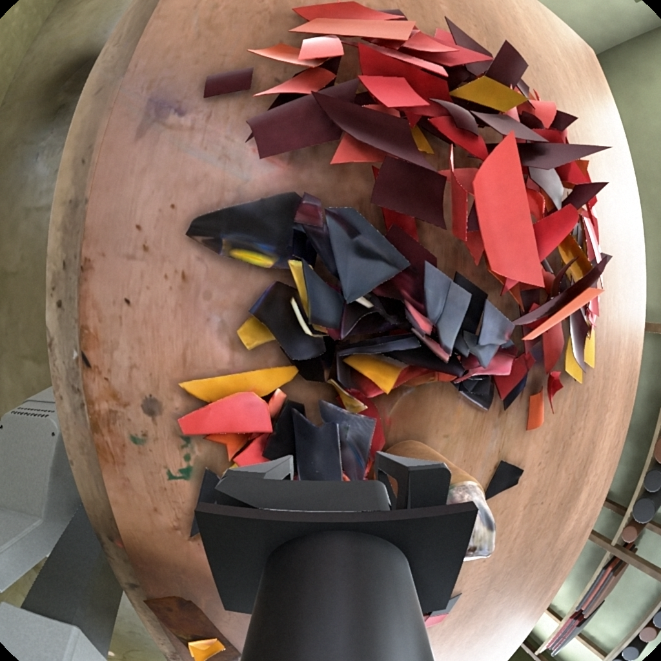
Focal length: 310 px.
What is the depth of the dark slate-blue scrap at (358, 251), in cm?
21.5
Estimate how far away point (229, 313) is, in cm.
21.6
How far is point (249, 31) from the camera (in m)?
0.189
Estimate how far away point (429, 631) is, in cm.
33.6
